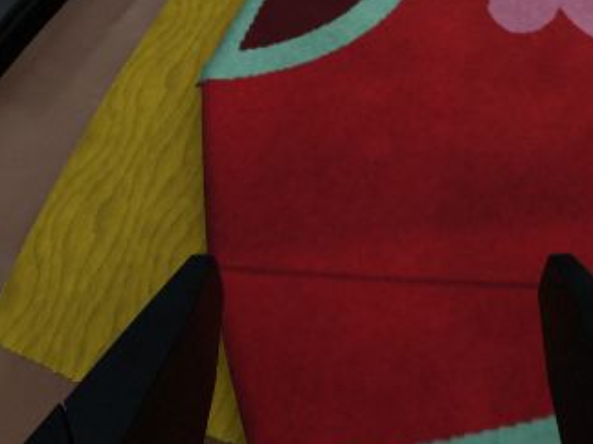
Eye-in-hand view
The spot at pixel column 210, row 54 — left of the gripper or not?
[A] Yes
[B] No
[A]
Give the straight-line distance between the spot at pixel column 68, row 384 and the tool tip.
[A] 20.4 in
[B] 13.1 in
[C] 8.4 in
[C]
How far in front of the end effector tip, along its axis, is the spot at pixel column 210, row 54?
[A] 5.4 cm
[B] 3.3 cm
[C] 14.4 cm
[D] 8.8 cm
[C]
